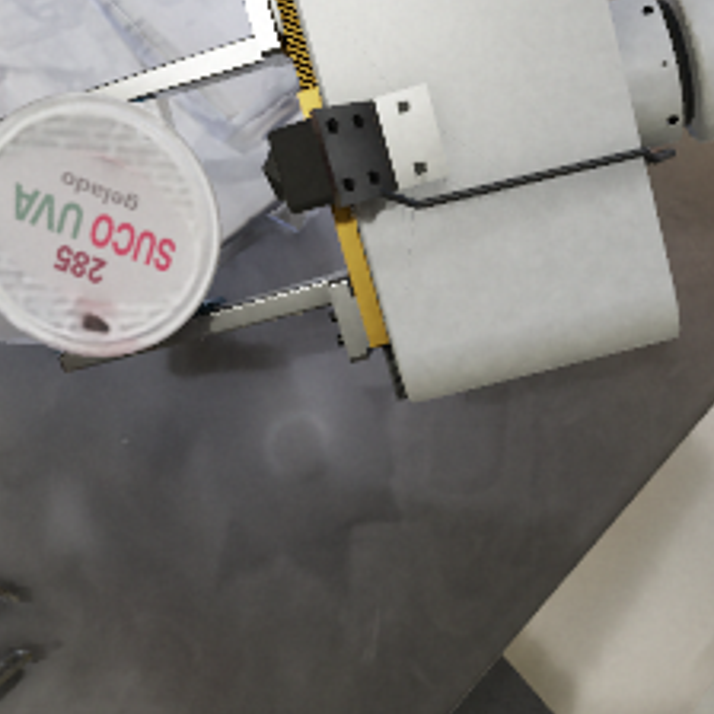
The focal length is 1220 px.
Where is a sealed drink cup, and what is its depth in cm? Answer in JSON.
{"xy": [97, 266], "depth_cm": 35.1}
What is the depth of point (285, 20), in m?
0.370
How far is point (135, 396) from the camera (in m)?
0.505
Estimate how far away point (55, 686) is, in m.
0.487
